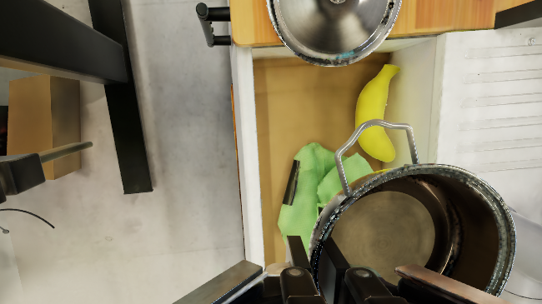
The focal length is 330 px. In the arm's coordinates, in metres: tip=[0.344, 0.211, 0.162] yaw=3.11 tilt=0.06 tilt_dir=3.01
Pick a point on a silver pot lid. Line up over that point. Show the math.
Silver pot lid: at (354, 12)
Going straight down, the gripper lands at: (266, 176)
Error right in the image ≈ 0.050 m
Error up in the image ≈ 0.140 m
Image right, in the arm's axes = (cos(yaw), sin(yaw)) = (cos(3.11), sin(3.11)) = (-1.000, 0.032)
Image up, in the arm's axes = (-sin(yaw), cos(yaw)) = (-0.032, -1.000)
Move = error right * image right + error up * image up = 0.050 * (-1.000, 0.032) + 0.140 * (-0.032, -1.000) = (-0.054, -0.138) m
Goal = tip + move = (0.344, 0.211) + (-0.054, -0.138) = (0.290, 0.073) m
Distance to move = sqrt((-0.054)^2 + (-0.138)^2) = 0.148 m
Lined up before the move (within 0.02 m)? 0.148 >= 0.02, so no
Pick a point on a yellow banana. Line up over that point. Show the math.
Yellow banana: at (372, 91)
Going straight down, the gripper lands at: (266, 176)
Error right in the image ≈ 0.101 m
Error up in the image ≈ 0.089 m
Image right, in the arm's axes = (cos(yaw), sin(yaw)) = (cos(3.11), sin(3.11)) = (-1.000, 0.032)
Image up, in the arm's axes = (-sin(yaw), cos(yaw)) = (-0.032, -1.000)
Move = error right * image right + error up * image up = 0.101 * (-1.000, 0.032) + 0.089 * (-0.032, -1.000) = (-0.104, -0.086) m
Goal = tip + move = (0.344, 0.211) + (-0.104, -0.086) = (0.240, 0.125) m
Distance to move = sqrt((-0.104)^2 + (-0.086)^2) = 0.135 m
Lined up before the move (within 0.02 m)? 0.135 >= 0.02, so no
